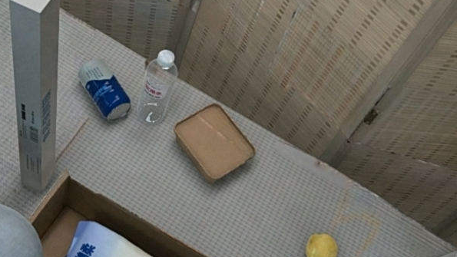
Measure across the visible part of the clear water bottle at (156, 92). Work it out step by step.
True span ~ 5.8 cm
Opposite edges: (141, 88), (170, 96)
Span in pixels = sqrt((170 - 141)**2 + (96 - 88)**2) = 30 px
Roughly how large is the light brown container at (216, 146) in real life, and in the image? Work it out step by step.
True span ~ 14.2 cm
Opposite edges: (192, 113), (234, 169)
Span in pixels = sqrt((234 - 192)**2 + (169 - 113)**2) = 70 px
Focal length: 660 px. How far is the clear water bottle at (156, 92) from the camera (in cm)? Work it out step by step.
Distance from the camera = focal length * true span / span in pixels = 660 * 5.8 / 30 = 127.6 cm
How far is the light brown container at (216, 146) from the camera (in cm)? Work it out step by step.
Distance from the camera = focal length * true span / span in pixels = 660 * 14.2 / 70 = 133.9 cm
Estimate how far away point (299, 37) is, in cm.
145.2
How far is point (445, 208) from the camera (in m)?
1.75
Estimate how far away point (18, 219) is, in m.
0.62
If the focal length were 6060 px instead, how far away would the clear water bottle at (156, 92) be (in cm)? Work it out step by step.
Distance from the camera = focal length * true span / span in pixels = 6060 * 5.8 / 30 = 1171.6 cm
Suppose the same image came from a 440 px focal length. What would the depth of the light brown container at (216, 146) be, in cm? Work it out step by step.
Distance from the camera = focal length * true span / span in pixels = 440 * 14.2 / 70 = 89.3 cm
